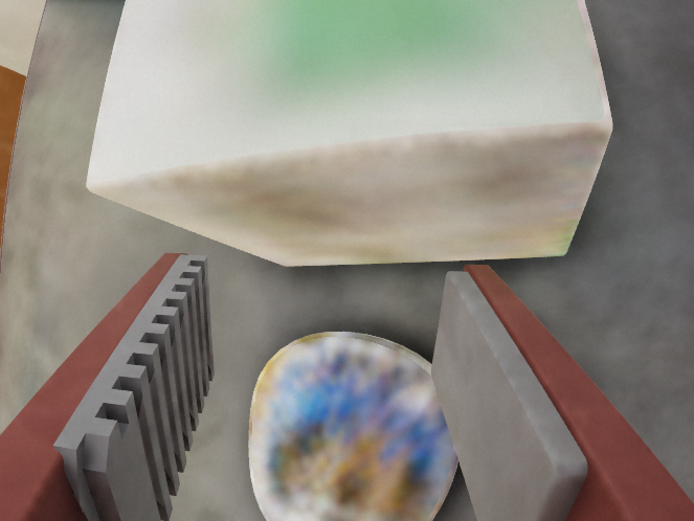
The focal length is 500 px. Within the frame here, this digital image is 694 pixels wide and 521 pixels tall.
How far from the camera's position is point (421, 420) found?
112mm

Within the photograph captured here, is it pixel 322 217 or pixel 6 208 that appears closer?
pixel 322 217

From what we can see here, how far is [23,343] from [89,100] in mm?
104

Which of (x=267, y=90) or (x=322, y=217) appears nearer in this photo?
(x=267, y=90)

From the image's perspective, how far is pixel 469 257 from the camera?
0.382 ft

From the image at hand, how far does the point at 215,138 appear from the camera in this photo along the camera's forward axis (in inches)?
2.50

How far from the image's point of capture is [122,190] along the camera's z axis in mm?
71

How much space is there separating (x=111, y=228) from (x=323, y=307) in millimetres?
87

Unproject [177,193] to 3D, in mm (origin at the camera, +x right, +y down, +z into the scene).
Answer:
(-25, -10, 72)

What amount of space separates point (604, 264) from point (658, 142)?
0.114ft

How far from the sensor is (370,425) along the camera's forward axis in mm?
116

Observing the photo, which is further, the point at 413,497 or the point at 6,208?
the point at 6,208

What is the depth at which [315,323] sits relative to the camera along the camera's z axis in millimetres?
132

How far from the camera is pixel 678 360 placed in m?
0.099

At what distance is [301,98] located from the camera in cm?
6.0

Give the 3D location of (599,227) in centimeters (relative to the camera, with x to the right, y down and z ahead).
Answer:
(6.1, -0.7, 11.1)

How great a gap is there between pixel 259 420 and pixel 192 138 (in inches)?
3.31
